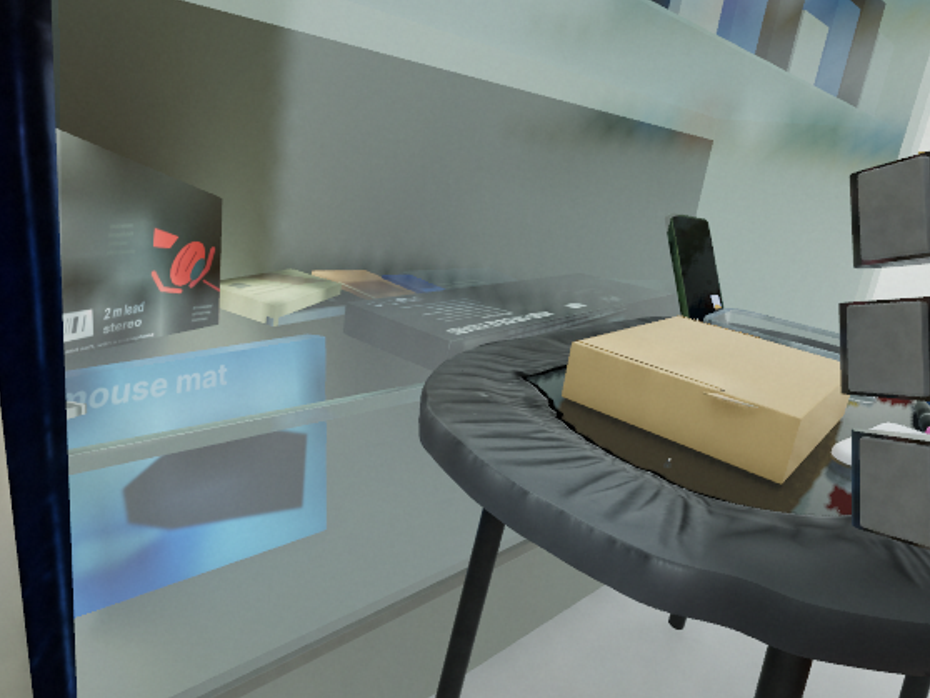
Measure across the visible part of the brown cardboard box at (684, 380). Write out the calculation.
Real span: about 19.4 cm
Endpoints: (571, 343), (830, 429)
Span in the image = sqrt((830 - 571)^2 + (429 - 343)^2) = 273 px
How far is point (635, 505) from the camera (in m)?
0.327
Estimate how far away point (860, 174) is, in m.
0.185
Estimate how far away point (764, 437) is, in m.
0.386
